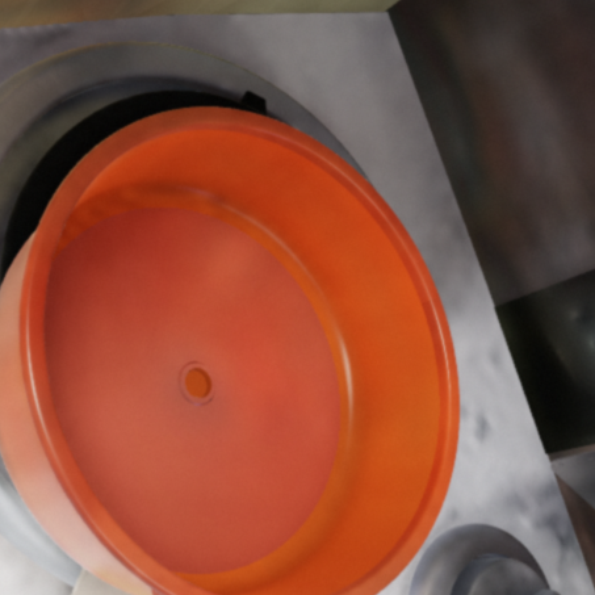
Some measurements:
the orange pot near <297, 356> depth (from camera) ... 20.6 cm.
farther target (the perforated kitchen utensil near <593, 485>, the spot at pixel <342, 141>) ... The spot at pixel <342, 141>.
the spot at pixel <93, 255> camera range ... 18.3 cm.
